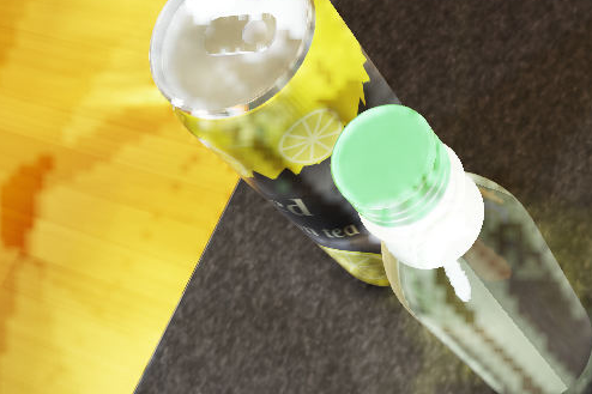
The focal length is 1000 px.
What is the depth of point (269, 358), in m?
0.427
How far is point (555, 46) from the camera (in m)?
0.435
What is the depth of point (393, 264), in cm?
28.1
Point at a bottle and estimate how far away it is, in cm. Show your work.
Pixel: (385, 145)
Endpoints: (352, 121), (432, 212)
Size in the image = sqrt((432 - 352)^2 + (212 - 121)^2) = 121 px
True size ≈ 3.0 cm
Depth = focal length * true size / size in the image = 1000 * 3.0 / 121 = 24.8 cm
